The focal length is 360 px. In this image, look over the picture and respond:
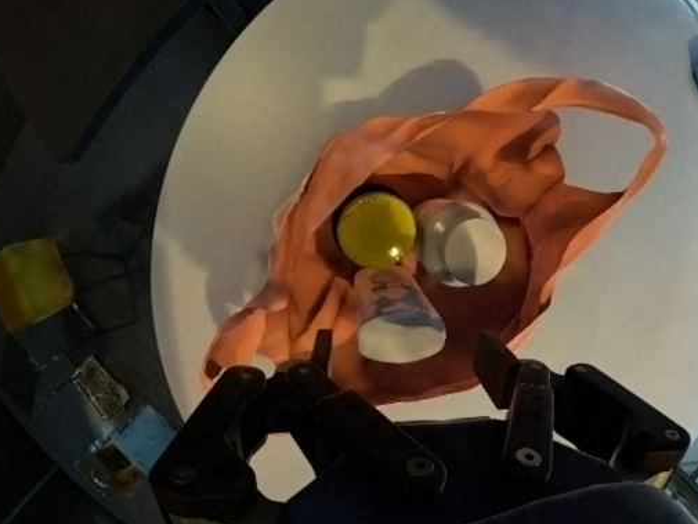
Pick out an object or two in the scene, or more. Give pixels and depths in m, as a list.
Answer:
- deodorant bottle (393,278): 0.249 m
- light-blue box (134,438): 1.323 m
- yellow pouffe (33,286): 1.131 m
- mesh basket (86,378): 1.451 m

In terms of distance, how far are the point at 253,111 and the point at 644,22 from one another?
1.471 ft

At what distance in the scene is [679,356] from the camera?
329 millimetres

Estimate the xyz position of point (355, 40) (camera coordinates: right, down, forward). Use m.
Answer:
(0.005, -0.183, 0.256)

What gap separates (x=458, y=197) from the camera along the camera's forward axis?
283 mm

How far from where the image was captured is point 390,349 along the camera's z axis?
7.12 inches

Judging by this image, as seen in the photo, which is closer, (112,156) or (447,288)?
(447,288)

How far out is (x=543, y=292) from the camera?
0.180 metres

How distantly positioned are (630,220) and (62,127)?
2.047 ft

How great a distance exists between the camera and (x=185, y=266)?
0.969 ft

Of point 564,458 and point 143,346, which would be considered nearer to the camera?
point 564,458

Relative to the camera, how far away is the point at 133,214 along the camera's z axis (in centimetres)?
135.0

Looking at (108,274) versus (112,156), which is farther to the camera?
(108,274)

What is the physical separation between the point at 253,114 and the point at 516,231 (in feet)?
0.811

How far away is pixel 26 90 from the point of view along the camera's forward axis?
27.5cm

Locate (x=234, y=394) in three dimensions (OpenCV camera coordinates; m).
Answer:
(-0.032, 0.038, 0.092)

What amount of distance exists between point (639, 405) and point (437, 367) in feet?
0.626

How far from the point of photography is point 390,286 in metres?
0.230
